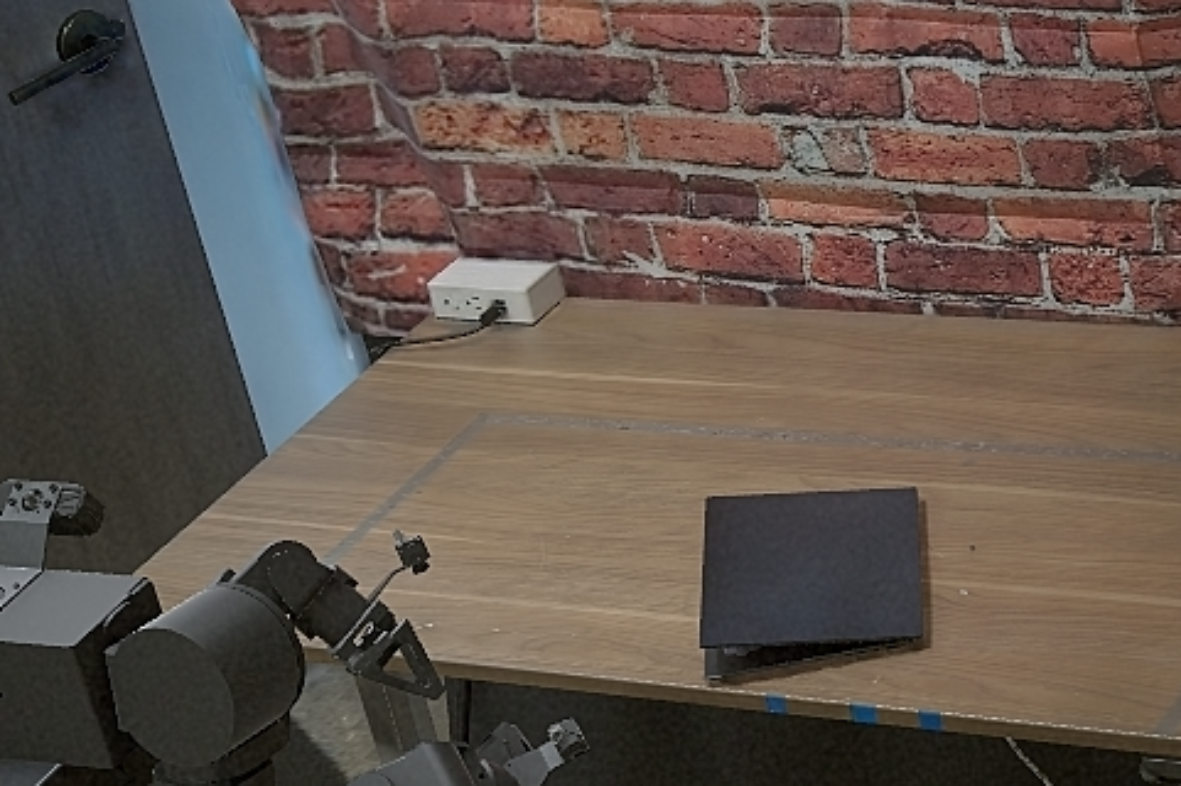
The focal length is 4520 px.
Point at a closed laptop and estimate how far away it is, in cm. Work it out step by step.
Pixel: (782, 571)
Edge pixels: (702, 588), (920, 578)
Size in pixels = √((920 - 702)² + (588 - 578)²) = 218 px
Actual size ≈ 21.1 cm
Distance = focal length × actual size / size in pixels = 4520 × 21.1 / 218 = 437.5 cm
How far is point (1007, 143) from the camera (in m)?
4.755
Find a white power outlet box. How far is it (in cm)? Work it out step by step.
Pixel: (487, 281)
Edge pixels: (427, 287), (566, 295)
Size in pixels = √((566 - 427)² + (295 - 287)²) = 139 px
Actual size ≈ 16.0 cm
Distance = focal length × actual size / size in pixels = 4520 × 16.0 / 139 = 520.3 cm
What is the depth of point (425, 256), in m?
5.244
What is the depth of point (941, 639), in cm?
430.0
